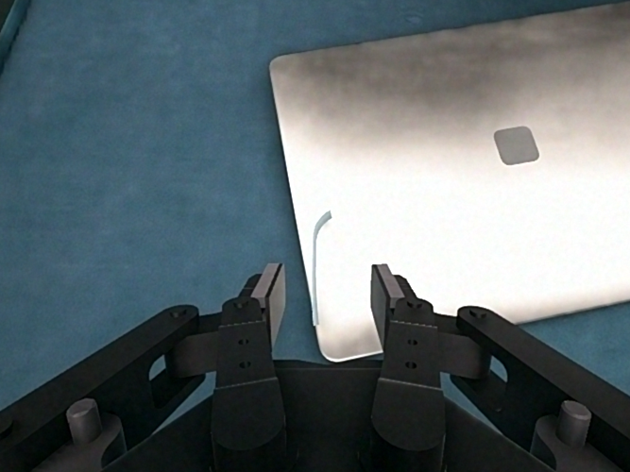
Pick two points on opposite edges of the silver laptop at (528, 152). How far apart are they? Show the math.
Physical span ≈ 21.1 cm
Endpoints: (502, 20), (561, 315)
Span in the image = √((561 − 502)² + (315 − 20)²) = 301 px
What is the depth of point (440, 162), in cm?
22.6
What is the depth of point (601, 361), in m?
0.208
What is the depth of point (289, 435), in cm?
6.3
